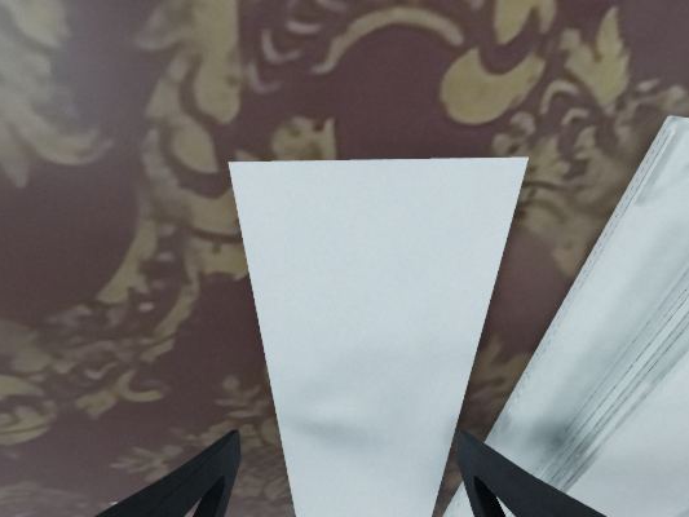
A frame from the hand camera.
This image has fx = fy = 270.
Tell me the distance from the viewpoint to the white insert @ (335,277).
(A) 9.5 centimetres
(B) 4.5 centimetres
A
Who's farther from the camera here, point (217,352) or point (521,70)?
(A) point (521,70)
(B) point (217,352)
B
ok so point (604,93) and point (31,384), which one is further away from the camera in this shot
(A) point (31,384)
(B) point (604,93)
A
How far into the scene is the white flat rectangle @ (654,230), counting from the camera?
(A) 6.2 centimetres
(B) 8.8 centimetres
B
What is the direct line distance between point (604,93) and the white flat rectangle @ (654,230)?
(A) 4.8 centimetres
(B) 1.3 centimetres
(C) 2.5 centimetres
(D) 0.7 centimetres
A
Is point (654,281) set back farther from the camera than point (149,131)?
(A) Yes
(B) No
A
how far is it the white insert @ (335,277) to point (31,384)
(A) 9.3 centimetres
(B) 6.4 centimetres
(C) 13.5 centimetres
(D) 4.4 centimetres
C
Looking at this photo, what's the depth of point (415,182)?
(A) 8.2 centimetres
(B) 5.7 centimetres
A
